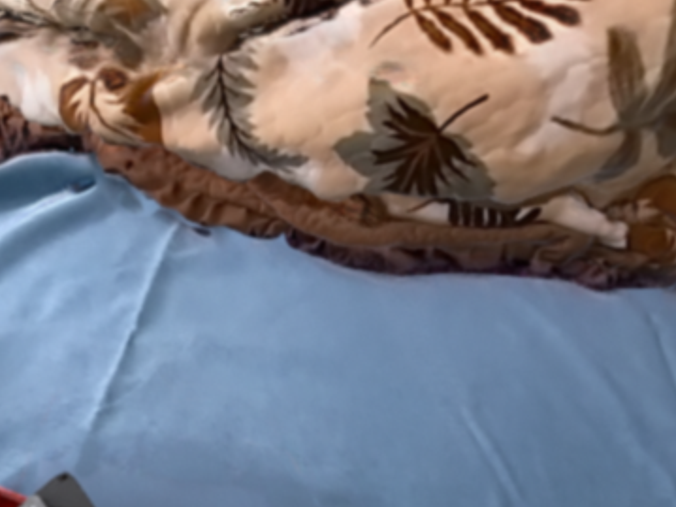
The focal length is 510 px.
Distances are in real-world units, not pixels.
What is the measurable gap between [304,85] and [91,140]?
27.8 centimetres

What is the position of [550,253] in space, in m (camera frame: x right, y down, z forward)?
(0.211, -0.007, 0.580)

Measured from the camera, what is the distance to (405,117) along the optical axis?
0.439 m

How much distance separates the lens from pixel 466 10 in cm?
43.3

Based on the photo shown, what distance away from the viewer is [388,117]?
44.0cm

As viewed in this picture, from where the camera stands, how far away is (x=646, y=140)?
47.1 centimetres

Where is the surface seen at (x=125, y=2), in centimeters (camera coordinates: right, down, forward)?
(-21.0, -24.8, 45.1)

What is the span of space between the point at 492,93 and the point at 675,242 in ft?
0.868

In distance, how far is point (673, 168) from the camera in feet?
1.717

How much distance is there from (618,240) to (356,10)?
1.125ft

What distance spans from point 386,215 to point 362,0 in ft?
0.679

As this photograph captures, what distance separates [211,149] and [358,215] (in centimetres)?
16.5

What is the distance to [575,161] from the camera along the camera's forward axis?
0.471 meters

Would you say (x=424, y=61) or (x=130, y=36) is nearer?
(x=424, y=61)

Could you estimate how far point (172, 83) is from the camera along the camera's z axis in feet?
1.456

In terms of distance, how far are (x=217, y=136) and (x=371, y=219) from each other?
17.7 centimetres

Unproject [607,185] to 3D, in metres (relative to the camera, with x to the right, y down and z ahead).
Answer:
(0.245, -0.071, 0.531)

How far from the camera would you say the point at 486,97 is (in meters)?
0.432

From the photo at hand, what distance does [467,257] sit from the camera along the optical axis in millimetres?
572
